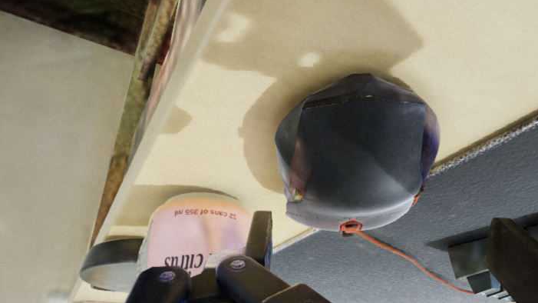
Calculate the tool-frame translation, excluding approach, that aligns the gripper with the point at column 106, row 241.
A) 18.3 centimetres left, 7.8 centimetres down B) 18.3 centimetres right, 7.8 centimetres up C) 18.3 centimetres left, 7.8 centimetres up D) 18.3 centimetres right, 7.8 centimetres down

A

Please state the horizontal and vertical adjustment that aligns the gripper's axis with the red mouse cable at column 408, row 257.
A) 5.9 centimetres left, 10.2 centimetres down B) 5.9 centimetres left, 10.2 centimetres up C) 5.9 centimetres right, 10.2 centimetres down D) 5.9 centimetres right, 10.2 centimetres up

C

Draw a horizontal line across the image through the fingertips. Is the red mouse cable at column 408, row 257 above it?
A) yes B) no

B

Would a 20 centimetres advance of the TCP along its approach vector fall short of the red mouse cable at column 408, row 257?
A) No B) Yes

A

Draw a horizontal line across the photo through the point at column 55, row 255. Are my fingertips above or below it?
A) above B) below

A

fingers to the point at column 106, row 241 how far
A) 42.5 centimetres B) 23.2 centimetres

B

